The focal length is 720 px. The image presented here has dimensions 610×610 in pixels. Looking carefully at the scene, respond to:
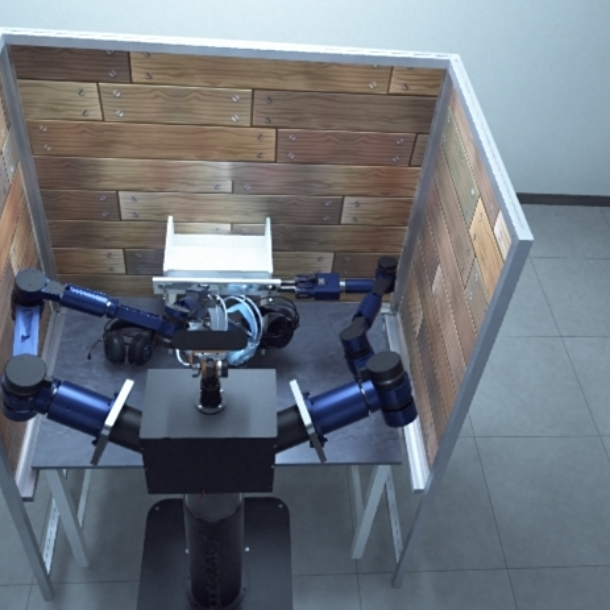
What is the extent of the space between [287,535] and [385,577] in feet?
1.818

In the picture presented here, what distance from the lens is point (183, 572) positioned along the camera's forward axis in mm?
2353

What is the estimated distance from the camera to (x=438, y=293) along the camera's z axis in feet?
7.104

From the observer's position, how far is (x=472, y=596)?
2.754 m

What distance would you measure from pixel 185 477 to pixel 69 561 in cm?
137.6

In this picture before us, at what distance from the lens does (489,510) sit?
3000 mm

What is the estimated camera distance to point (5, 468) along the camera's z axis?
1969 millimetres

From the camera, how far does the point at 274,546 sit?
2.432m

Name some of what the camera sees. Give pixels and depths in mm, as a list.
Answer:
- black headphones [141, 341]: 2362 mm
- light blue headphones [235, 356]: 2229 mm

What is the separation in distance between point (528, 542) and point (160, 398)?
6.457ft

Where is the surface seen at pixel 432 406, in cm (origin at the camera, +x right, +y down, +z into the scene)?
(40.0, 31.7, 223.4)

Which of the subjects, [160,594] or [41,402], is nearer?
[41,402]

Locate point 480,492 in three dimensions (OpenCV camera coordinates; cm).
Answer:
(74.8, 79.7, 305.5)

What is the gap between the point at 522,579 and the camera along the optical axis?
2.812 meters

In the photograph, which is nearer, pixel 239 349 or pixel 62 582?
pixel 239 349

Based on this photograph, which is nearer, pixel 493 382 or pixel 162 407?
pixel 162 407

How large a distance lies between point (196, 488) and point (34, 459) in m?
0.739

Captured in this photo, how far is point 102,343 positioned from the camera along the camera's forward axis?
248.3 cm
